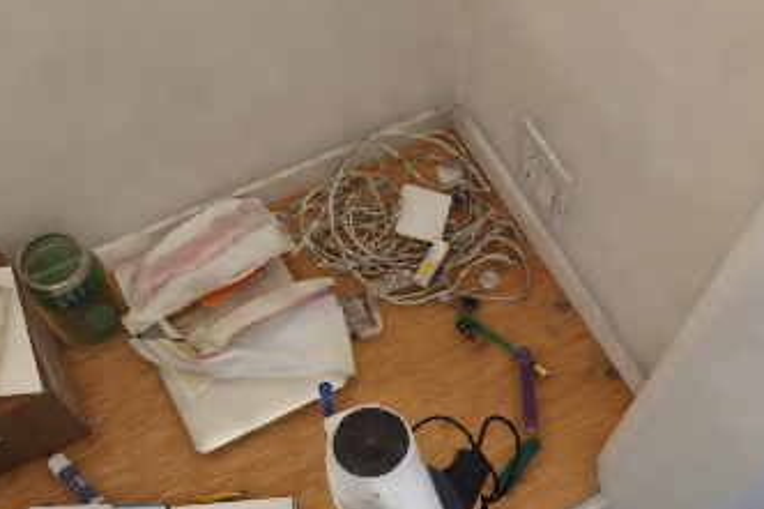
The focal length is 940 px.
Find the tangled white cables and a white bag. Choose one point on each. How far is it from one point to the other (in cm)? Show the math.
Tangled white cables: pixel (454, 173), depth ≈ 139.3 cm
White bag: pixel (228, 238), depth ≈ 127.7 cm
Difference in the image plane ≈ 32.7 cm
Depth difference = 139.3 - 127.7 = 11.6 cm
Straight-line distance = √(difference in the image plane² + depth difference²) = √(32.7² + 11.6²) = 34.7 cm
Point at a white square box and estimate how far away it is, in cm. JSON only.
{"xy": [417, 217], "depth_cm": 134.2}
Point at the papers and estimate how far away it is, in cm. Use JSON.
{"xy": [21, 367], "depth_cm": 107.5}
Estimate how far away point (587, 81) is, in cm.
104.9
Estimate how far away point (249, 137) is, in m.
1.26
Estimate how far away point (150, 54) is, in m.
1.05
